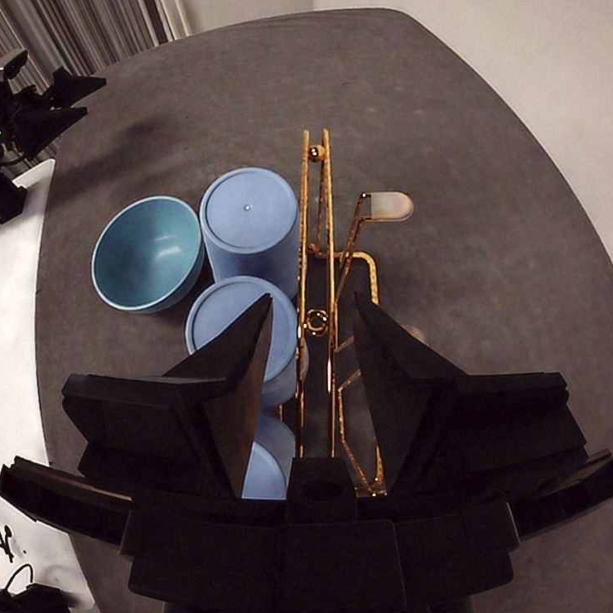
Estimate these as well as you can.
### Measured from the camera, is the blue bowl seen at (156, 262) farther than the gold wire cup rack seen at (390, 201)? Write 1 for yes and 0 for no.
1

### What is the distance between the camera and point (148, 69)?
47.2 centimeters

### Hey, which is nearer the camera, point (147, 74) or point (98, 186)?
Point (98, 186)

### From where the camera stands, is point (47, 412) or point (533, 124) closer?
Point (47, 412)

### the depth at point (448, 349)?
29.5 centimeters

